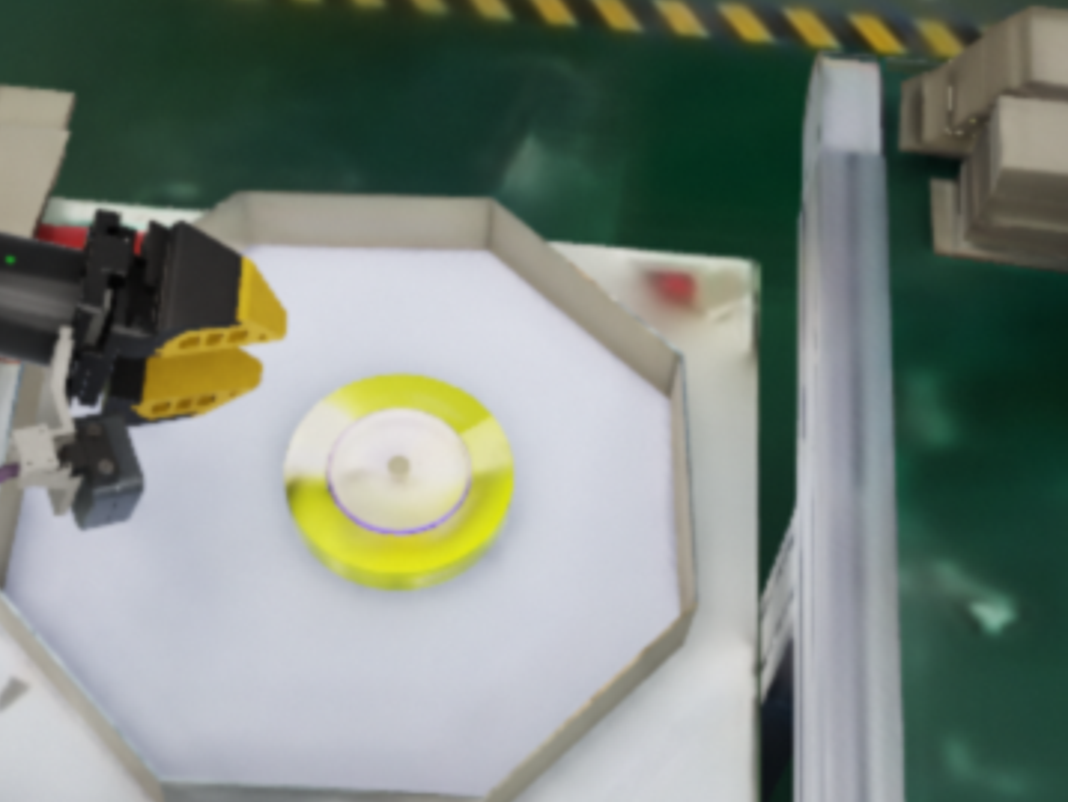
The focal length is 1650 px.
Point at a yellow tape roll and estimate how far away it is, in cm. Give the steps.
Position in the image: (350, 481)
Endpoints: (284, 481), (512, 481)
Size in pixels = 512 - 284 = 228 px
Physical size ≈ 12.2 cm
Distance = focal length × physical size / size in pixels = 1650 × 12.2 / 228 = 88.3 cm
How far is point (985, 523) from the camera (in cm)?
72.7
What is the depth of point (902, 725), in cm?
67.4
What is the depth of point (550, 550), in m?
0.89
